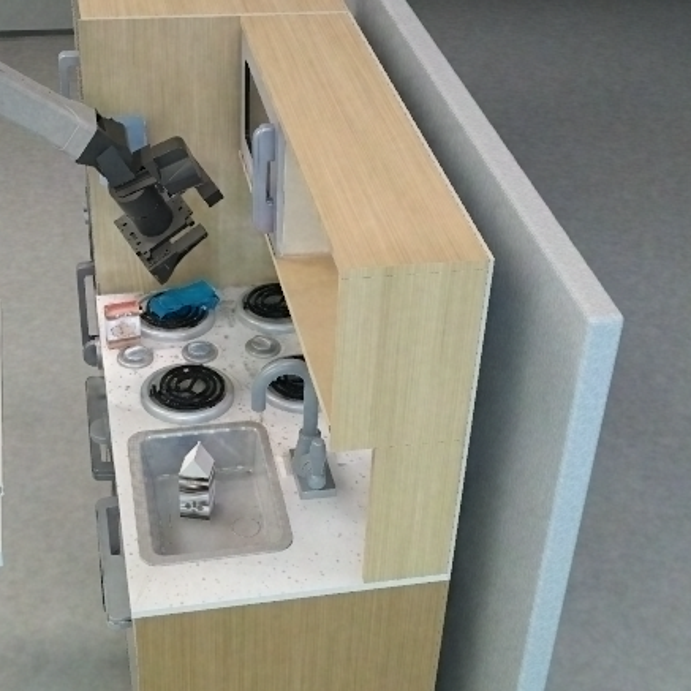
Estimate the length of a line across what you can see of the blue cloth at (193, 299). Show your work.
True span ≈ 9.7 cm
Endpoints: (155, 311), (215, 293)
Apparent span = sqrt((215 - 155)^2 + (311 - 293)^2) = 63 px
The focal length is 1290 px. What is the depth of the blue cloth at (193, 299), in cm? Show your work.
Distance from the camera = focal length * true span / apparent span = 1290 * 9.7 / 63 = 198.6 cm
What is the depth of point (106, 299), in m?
2.037
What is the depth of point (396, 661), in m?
1.667
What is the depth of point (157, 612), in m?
1.519
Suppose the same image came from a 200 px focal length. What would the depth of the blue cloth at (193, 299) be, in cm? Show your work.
Distance from the camera = focal length * true span / apparent span = 200 * 9.7 / 63 = 30.8 cm
